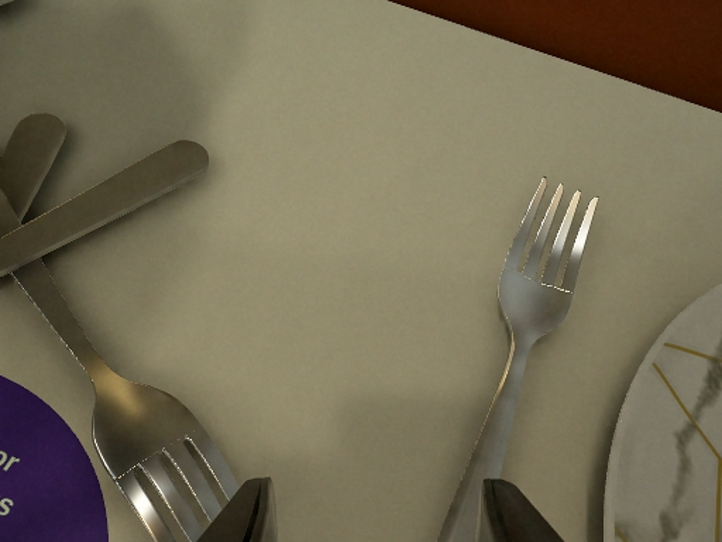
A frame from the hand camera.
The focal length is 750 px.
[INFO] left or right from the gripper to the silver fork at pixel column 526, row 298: right
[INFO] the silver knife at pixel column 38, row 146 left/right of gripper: left
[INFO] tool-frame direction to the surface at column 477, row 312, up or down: down
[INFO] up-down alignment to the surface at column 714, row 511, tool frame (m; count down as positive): 0.079
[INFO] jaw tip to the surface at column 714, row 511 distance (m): 0.147
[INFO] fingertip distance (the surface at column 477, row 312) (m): 0.160
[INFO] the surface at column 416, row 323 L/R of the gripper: right
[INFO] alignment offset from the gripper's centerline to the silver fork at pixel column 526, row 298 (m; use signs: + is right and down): 0.054, 0.053
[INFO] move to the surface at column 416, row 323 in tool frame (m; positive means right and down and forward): 0.016, 0.055, 0.138
